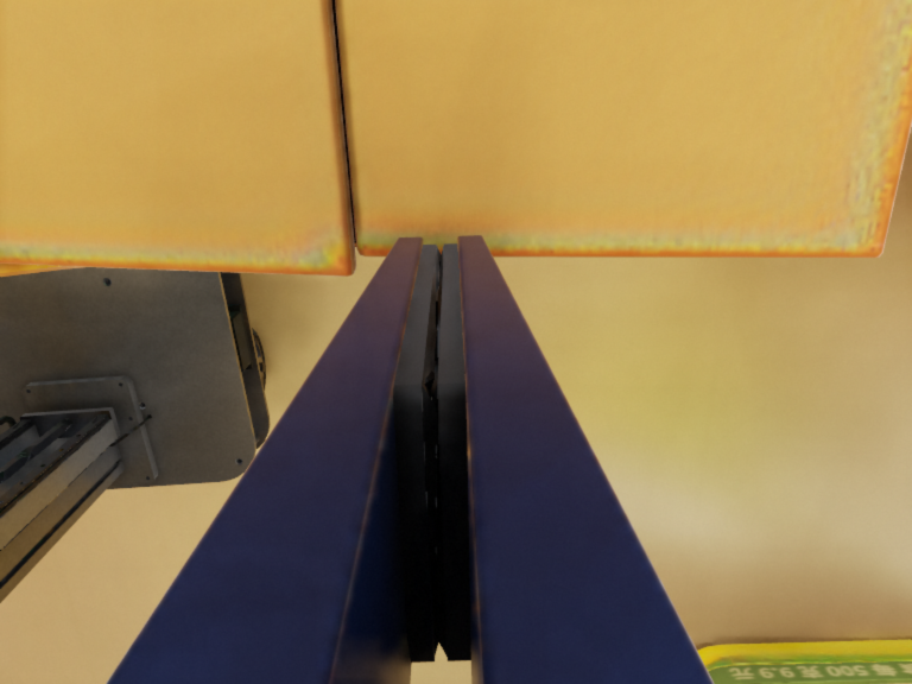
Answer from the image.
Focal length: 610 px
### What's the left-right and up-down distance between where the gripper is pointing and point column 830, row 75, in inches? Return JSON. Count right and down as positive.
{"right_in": 2.3, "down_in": -1.4}

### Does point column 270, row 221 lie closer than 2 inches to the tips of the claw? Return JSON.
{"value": true}

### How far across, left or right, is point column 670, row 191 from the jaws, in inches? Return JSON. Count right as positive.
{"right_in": 1.4}

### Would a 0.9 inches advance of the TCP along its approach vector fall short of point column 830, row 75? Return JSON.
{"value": false}

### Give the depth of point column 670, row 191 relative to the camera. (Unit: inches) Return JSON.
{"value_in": 3.9}

